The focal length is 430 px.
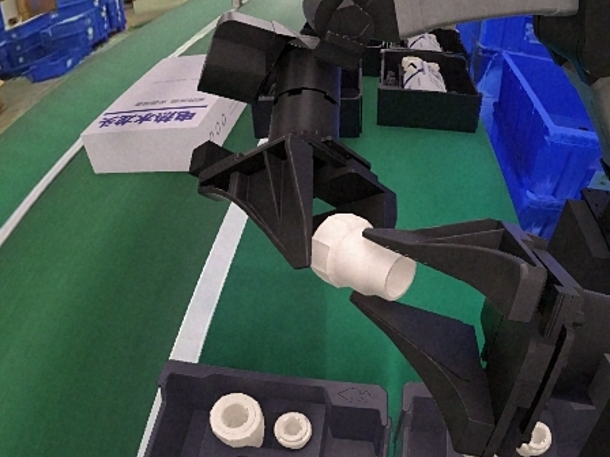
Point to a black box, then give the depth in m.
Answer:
[451,116], 0.772 m

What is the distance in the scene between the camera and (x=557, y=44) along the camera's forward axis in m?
0.357

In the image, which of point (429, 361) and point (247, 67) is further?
point (247, 67)

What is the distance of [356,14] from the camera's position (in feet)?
0.957

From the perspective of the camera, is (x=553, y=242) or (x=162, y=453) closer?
(x=162, y=453)

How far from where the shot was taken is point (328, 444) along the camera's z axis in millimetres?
365

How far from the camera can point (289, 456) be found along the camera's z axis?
0.320 metres

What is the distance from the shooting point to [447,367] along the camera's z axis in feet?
0.610

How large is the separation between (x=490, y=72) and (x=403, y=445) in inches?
44.75

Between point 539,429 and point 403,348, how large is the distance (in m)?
0.205

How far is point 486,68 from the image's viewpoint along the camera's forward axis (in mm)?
1110

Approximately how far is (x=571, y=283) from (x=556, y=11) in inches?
11.61

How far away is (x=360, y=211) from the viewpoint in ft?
1.098

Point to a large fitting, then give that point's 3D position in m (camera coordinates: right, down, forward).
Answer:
[228,419], at (-0.069, 0.165, 0.344)

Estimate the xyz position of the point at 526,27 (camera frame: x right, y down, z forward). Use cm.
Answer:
(60.6, -57.9, 100.9)

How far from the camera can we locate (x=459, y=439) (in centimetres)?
15.4

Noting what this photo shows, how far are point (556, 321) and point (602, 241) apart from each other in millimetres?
543

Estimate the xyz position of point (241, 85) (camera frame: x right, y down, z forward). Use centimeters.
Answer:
(-5.1, -11.5, 33.0)
